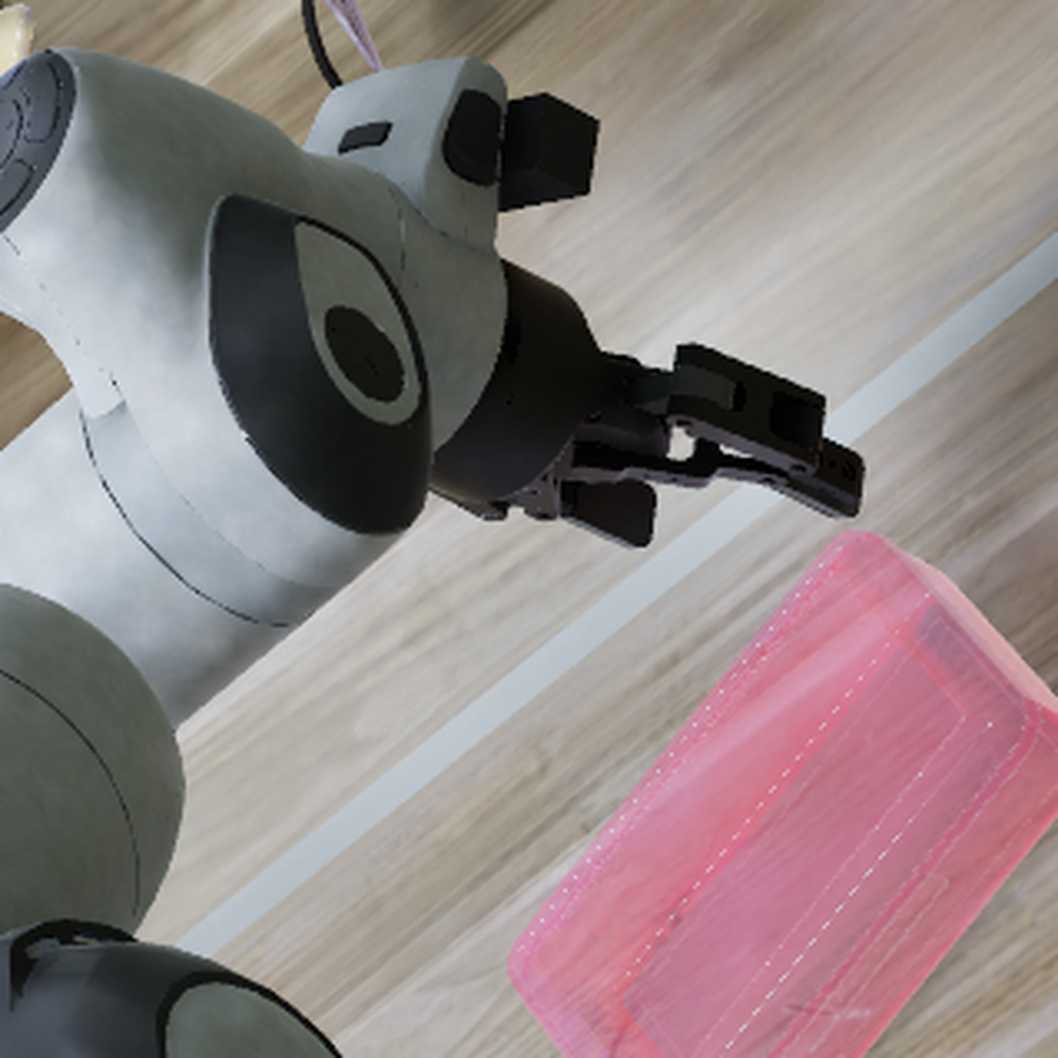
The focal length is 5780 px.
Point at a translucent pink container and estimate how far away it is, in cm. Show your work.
Position in the image: (734, 840)
Opposite edges: (667, 746), (938, 963)
Size in pixels = √((938 − 667)² + (963 − 746)²) = 347 px
Real size ≈ 12.3 cm
Depth = focal length × real size ÷ size in pixels = 5780 × 12.3 ÷ 347 = 204.9 cm
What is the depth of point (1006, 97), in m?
2.057
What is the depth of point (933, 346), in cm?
204.1
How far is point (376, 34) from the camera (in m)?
2.364
